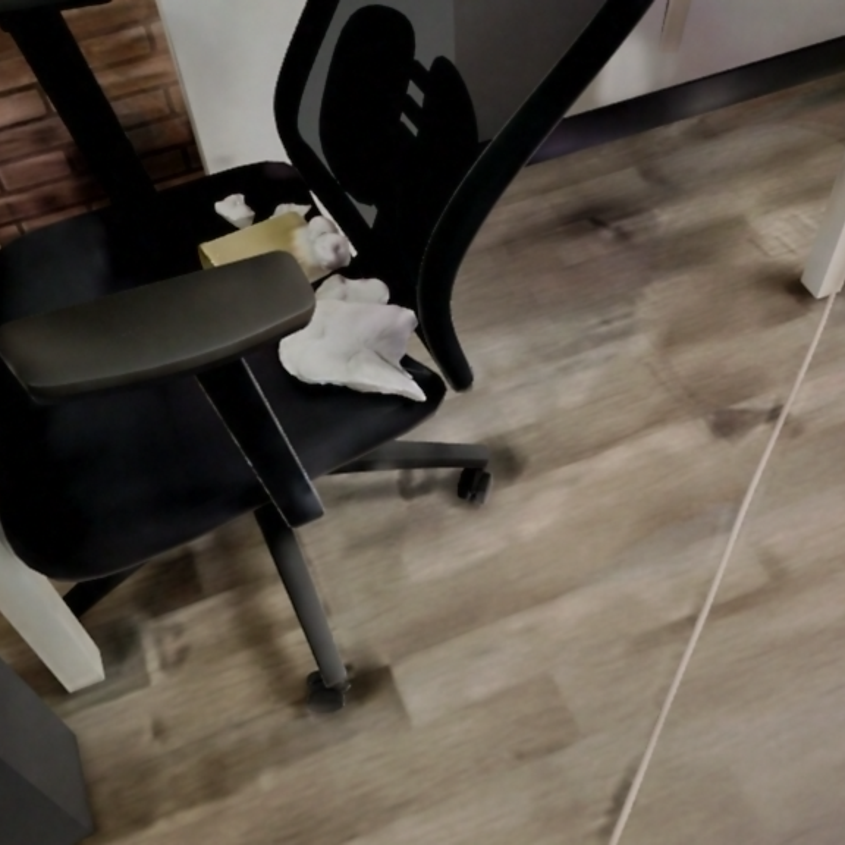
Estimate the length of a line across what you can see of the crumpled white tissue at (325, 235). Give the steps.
True size ≈ 6.7 cm
Edge pixels: (318, 217), (338, 268)
Apparent size = √((338 - 318)² + (268 - 217)²) = 55 px
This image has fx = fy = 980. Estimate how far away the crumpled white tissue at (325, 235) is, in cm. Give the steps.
Distance = focal length · true size / apparent size = 980 · 6.7 / 55 = 119.4 cm
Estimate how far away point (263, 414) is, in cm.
89.7
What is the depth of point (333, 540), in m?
1.501
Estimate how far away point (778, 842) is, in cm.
121.7
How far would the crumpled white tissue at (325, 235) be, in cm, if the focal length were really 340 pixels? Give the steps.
Distance = focal length · true size / apparent size = 340 · 6.7 / 55 = 41.4 cm
